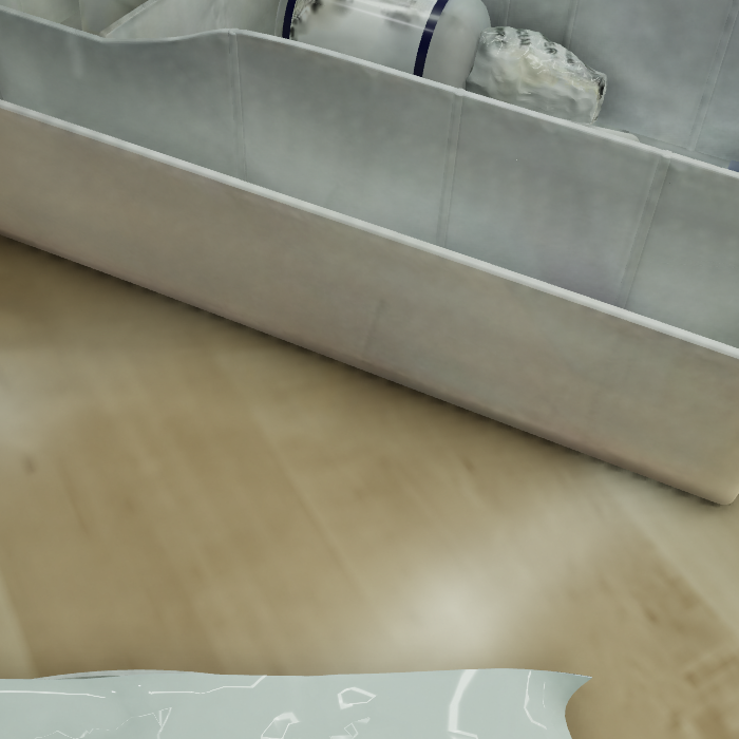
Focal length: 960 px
**Using depth, how far is the point at (550, 341) from the white compartment tray at pixel (349, 209), in mm?**
63 millimetres

**How far does the white compartment tray at pixel (349, 209) lie from the point of view of this shot, in mm?**
213 millimetres

**Does the point at (550, 341) fall at a range of less than 100 millimetres from the camera?**
Nope

